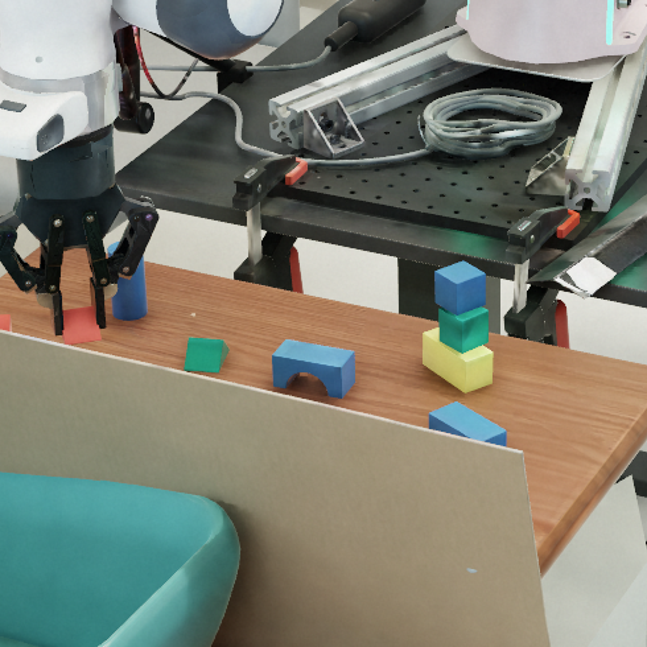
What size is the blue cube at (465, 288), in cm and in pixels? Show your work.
Real span ≈ 4.1 cm
Edges: (434, 288), (485, 288)
Apparent span = 485 - 434 = 51 px
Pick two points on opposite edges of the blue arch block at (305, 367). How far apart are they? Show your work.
Real span ≈ 6.7 cm
Edges: (272, 361), (354, 376)
Apparent span = √((354 - 272)² + (376 - 361)²) = 83 px
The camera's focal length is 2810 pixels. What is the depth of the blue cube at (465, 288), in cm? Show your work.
Depth = focal length · real span / apparent span = 2810 · 4.1 / 51 = 225.9 cm
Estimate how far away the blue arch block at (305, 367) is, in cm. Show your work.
Depth = focal length · real span / apparent span = 2810 · 6.7 / 83 = 226.8 cm
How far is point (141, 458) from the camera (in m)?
2.052
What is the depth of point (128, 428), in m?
2.034
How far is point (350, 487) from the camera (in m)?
1.974
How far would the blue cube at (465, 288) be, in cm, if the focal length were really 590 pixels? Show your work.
Depth = focal length · real span / apparent span = 590 · 4.1 / 51 = 47.4 cm
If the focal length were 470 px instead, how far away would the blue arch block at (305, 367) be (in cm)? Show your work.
Depth = focal length · real span / apparent span = 470 · 6.7 / 83 = 37.9 cm
